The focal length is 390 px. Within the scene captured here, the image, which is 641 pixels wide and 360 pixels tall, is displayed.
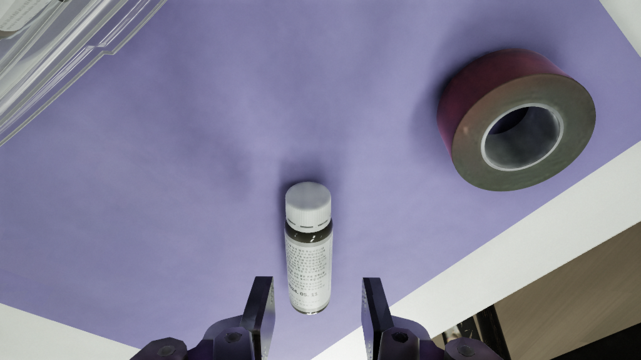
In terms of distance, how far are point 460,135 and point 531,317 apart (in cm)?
172.4

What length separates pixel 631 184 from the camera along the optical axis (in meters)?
0.20

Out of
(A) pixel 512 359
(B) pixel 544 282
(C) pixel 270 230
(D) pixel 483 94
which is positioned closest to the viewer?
(D) pixel 483 94

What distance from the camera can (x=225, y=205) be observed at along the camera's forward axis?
0.659ft

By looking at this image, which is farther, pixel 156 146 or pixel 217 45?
pixel 156 146

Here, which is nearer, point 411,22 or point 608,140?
point 411,22

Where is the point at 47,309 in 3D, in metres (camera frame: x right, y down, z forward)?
(-0.174, 0.082, 0.252)

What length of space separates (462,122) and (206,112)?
0.10 m

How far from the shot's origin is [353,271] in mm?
235

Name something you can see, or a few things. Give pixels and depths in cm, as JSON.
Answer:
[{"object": "white vial", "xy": [315, 217], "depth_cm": 17.6}]

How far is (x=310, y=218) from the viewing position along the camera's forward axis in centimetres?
17.6

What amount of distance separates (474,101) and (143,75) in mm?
127

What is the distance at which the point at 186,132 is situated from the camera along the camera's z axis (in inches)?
6.86

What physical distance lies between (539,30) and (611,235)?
139 millimetres

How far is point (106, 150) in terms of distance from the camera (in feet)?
0.59

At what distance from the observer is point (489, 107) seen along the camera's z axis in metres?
0.14

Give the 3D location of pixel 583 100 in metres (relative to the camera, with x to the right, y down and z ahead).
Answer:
(0.092, -0.028, 0.138)

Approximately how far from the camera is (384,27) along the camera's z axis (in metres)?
0.15
